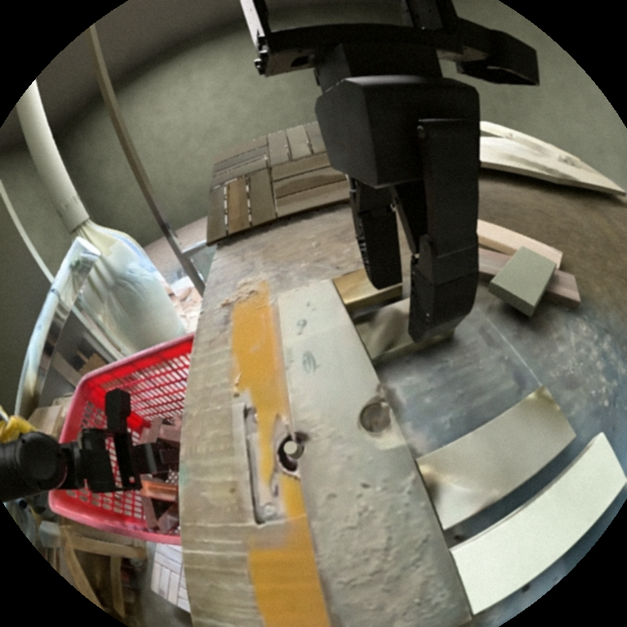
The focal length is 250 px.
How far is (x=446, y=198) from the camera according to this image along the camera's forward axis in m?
0.076

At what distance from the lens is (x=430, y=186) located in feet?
0.247

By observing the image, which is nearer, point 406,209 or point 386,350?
point 406,209

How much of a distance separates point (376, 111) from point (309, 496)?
181 millimetres

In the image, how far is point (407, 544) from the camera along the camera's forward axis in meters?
0.083

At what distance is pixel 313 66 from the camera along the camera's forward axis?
0.085 m

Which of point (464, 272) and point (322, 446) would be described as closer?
point (464, 272)

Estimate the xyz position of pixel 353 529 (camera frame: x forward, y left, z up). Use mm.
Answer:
(96, -21, -114)

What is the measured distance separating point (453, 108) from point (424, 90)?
1.5 cm

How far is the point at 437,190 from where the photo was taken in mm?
74

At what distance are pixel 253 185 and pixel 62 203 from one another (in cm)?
148.5

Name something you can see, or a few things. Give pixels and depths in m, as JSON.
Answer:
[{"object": "wooden deck tile", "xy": [243, 207], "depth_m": 0.454}, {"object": "wooden block", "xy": [171, 491], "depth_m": 0.453}, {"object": "red crate", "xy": [99, 375], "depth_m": 0.519}]

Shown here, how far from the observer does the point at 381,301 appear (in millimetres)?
232

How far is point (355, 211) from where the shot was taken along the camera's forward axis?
0.555 ft

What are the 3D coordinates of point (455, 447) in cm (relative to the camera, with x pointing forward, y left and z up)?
(11.4, -8.2, -7.7)

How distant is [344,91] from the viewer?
0.069 meters

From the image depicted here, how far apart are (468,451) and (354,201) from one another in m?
0.177

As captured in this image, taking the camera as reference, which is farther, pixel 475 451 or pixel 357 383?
pixel 357 383
